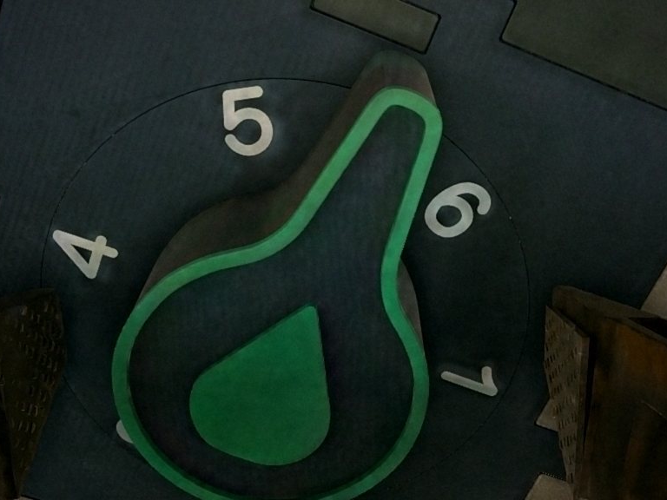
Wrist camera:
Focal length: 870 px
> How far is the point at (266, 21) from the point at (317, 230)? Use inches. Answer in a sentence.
The segment joining the point at (266, 21) and the point at (317, 230) has a length of 1.2 inches.
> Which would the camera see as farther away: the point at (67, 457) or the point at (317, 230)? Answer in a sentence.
For the point at (67, 457) versus the point at (317, 230), the deeper object is the point at (67, 457).
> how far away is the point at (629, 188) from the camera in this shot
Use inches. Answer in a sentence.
Seen from the camera, the point at (629, 188) lies at a depth of 4.9 inches.
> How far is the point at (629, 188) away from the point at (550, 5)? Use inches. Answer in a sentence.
The distance from the point at (629, 188) to the point at (550, 5) is 1.1 inches.
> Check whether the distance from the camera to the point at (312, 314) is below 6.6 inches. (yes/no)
Yes.
